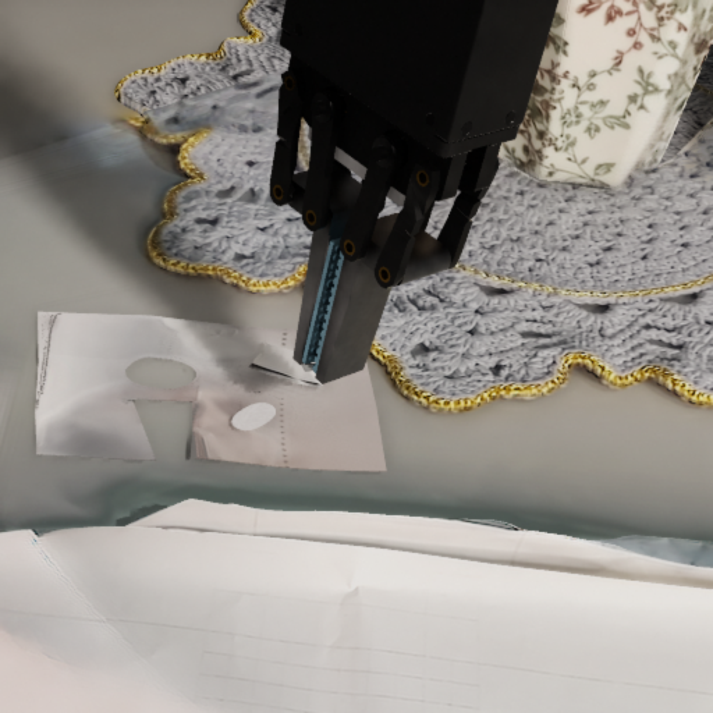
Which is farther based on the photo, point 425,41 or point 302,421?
point 302,421

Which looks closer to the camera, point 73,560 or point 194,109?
point 73,560

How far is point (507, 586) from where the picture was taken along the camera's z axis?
2.116ft

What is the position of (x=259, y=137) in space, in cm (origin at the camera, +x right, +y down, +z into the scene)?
(-5.2, -11.7, 92.1)

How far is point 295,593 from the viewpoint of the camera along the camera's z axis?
638 mm

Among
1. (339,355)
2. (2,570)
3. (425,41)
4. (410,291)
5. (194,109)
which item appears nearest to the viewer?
(425,41)

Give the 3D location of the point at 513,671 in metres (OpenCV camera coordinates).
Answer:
(0.056, 0.113, 0.621)

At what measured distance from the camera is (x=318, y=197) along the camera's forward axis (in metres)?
0.663

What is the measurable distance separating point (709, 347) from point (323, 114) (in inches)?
10.19

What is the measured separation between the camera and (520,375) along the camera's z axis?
0.778 m

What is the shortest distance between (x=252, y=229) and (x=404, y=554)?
9.83 inches

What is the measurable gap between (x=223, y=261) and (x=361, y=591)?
236 mm

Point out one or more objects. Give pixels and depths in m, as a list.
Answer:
- paper offcut [343,408]: 0.747 m

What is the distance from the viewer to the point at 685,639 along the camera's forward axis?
0.635m

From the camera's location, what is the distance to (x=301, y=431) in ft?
2.404

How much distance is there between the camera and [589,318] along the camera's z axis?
821mm

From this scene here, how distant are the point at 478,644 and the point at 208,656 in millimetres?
98

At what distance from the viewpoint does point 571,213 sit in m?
0.895
